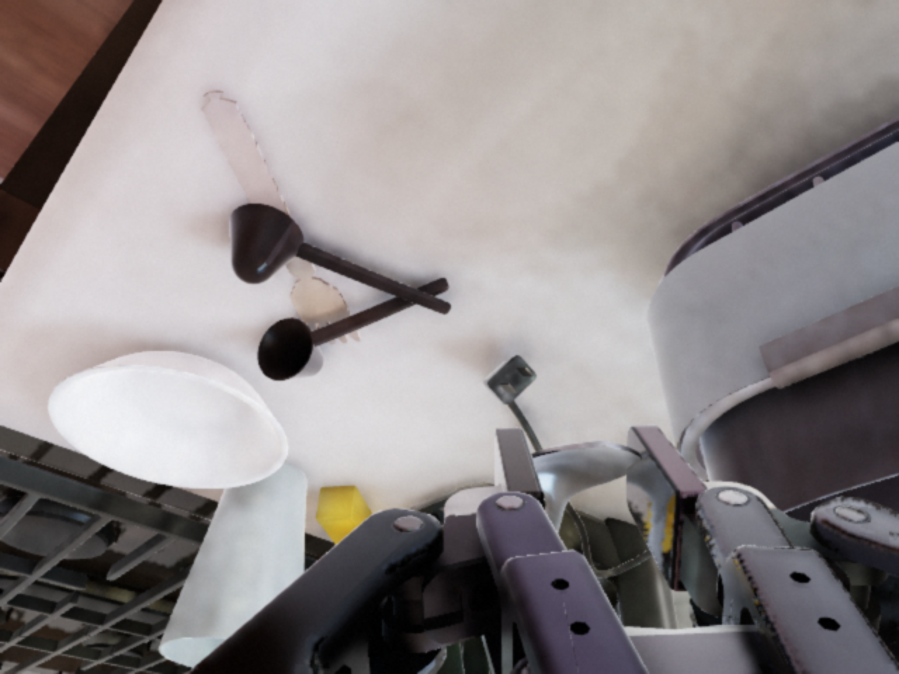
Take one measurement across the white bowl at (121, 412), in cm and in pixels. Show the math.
Physical size: about 13.1 cm
Opposite edges: (49, 397), (286, 437)
Apparent size = sqrt((286 - 49)^2 + (437 - 397)^2) = 240 px
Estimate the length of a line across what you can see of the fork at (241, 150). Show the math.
Physical size: about 5.6 cm
Opposite edges: (211, 91), (270, 206)
Apparent size = sqrt((270 - 211)^2 + (206 - 91)^2) = 129 px
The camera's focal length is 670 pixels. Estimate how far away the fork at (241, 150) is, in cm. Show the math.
Distance = focal length * physical size / apparent size = 670 * 5.6 / 129 = 29.1 cm
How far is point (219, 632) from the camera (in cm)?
39.2
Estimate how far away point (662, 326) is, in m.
0.250
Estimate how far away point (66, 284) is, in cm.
35.1
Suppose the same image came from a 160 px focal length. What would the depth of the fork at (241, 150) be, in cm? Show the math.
Distance = focal length * physical size / apparent size = 160 * 5.6 / 129 = 6.9 cm
